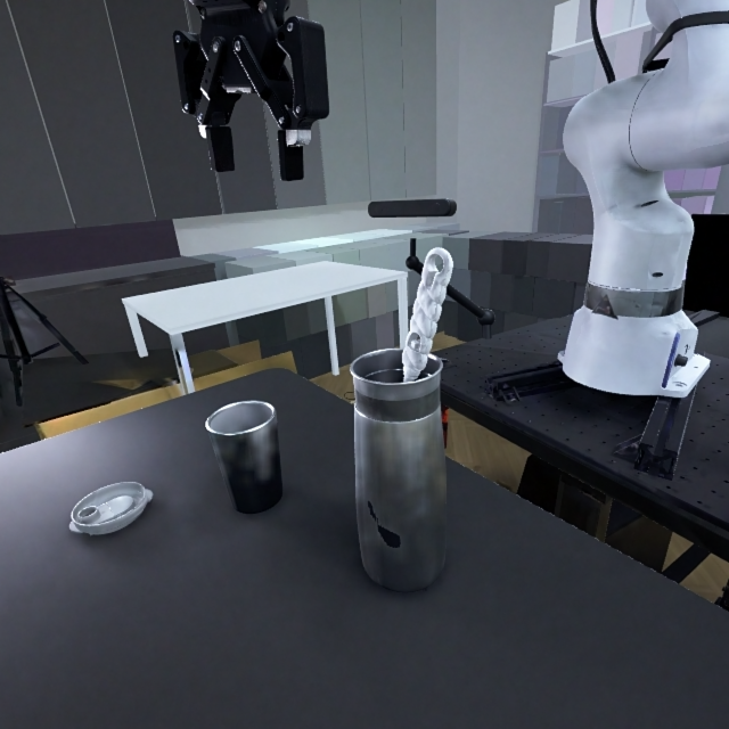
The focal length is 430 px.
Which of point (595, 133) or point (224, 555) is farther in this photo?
point (595, 133)

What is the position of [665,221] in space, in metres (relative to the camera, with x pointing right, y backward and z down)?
(0.361, -0.513, -0.171)

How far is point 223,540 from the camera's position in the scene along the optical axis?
512mm

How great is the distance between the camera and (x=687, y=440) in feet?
1.816

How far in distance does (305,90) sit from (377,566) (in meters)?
0.417

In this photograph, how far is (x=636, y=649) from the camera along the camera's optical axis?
1.194ft

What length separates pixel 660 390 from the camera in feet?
1.879

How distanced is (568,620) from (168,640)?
0.371m

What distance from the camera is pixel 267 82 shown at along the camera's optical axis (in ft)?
1.034

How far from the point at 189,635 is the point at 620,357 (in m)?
0.599

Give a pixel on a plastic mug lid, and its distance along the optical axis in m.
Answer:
(96, 518), 0.540 m

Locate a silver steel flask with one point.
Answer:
(409,422)

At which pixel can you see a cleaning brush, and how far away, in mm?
[426, 306], 314 mm

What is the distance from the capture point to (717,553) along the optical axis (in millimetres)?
426

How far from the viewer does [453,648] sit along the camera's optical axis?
375mm

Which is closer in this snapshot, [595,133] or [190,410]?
[595,133]

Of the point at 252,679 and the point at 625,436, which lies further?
the point at 625,436

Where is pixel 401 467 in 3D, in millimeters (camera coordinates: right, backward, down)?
(32, -373, 90)

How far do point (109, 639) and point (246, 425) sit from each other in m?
0.262

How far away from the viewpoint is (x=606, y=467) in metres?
0.517
